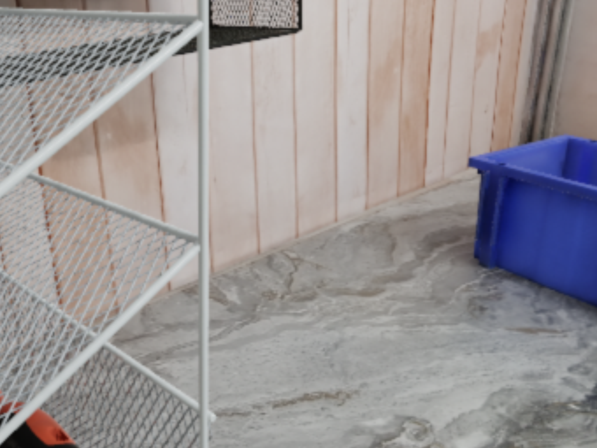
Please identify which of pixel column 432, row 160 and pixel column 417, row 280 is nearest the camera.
Pixel column 417, row 280.
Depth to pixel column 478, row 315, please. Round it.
Approx. 28 inches.
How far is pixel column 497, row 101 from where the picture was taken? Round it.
Approx. 49 inches.
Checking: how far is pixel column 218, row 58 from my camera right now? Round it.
Approx. 30 inches.
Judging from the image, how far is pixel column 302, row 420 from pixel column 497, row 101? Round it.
Approx. 33 inches.
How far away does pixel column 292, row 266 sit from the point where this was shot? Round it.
Approx. 31 inches.
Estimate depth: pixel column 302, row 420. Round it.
Approx. 21 inches.
